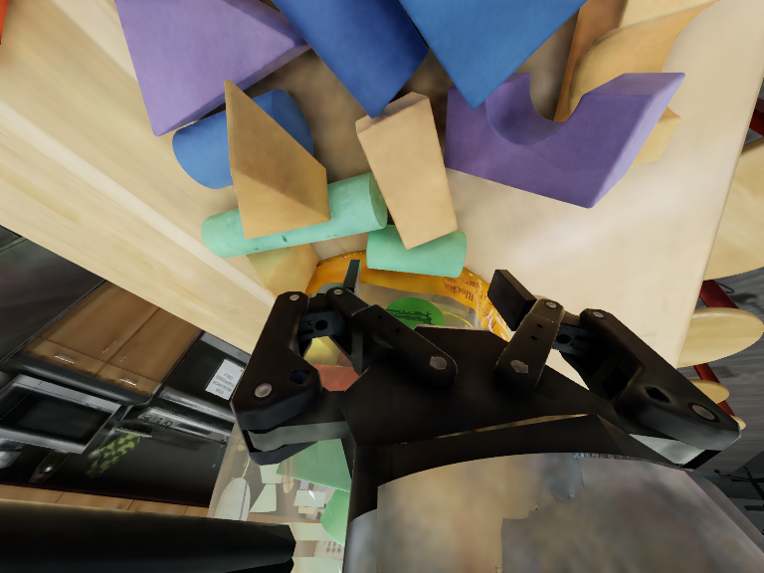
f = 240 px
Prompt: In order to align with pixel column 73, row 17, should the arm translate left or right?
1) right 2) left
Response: 2

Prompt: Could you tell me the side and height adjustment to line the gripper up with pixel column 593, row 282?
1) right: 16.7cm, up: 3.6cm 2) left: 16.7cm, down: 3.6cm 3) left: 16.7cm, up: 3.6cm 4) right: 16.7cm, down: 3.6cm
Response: 4

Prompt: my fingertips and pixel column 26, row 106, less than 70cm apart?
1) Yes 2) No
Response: 1

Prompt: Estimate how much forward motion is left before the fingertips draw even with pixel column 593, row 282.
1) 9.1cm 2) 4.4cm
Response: 2

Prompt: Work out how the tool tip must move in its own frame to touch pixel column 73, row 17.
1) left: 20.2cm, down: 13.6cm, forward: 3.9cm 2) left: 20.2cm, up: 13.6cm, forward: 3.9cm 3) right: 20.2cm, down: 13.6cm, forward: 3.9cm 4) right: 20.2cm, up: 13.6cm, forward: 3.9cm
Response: 2

